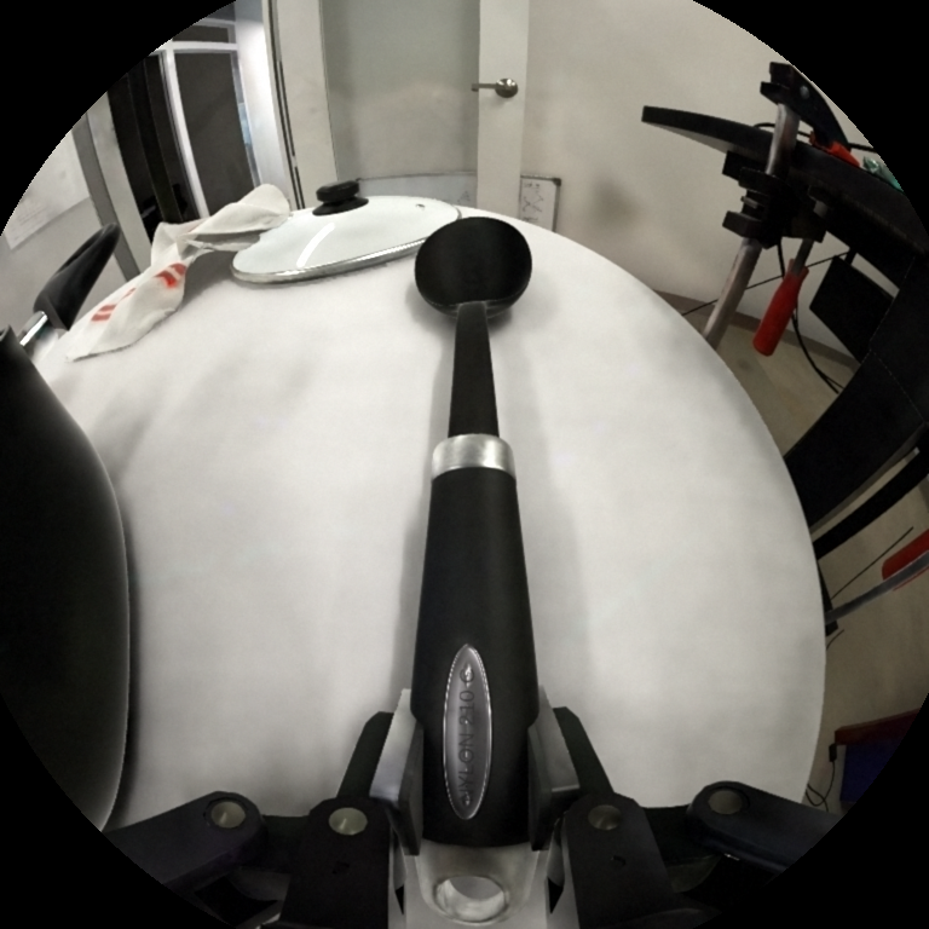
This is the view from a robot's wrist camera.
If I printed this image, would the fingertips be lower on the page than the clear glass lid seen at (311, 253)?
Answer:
Yes.
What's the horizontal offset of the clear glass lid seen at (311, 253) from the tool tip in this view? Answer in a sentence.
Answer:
In the left-right direction, the clear glass lid is displaced from the claw by 126mm left.
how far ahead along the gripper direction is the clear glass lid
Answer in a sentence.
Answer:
The along-axis distance from the fingertips to the clear glass lid works out to 154mm.
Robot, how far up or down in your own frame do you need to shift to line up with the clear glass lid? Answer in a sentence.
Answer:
Viewed through the wrist-mounted camera, the clear glass lid is displaced vertically from the gripper's boresight by 238mm up.
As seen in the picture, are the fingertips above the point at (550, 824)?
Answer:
Yes.
